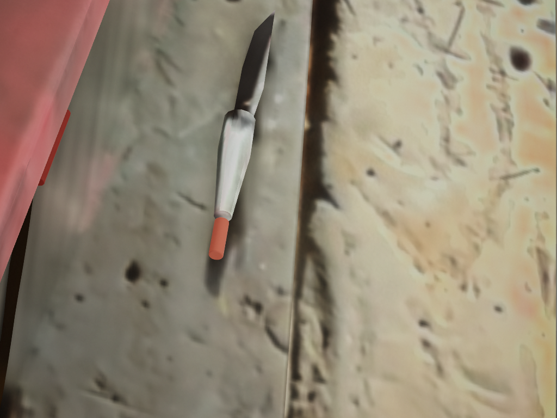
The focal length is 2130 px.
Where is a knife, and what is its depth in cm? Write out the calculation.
Position in the image: (237, 142)
Opposite edges: (221, 130), (252, 136)
Size in the image = sqrt((252 - 221)^2 + (136 - 130)^2) = 32 px
True size ≈ 1.8 cm
Distance from the camera = focal length * true size / size in the image = 2130 * 1.8 / 32 = 119.8 cm
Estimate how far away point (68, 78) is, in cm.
109.8
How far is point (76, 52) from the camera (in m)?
1.10
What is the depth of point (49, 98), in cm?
107.5
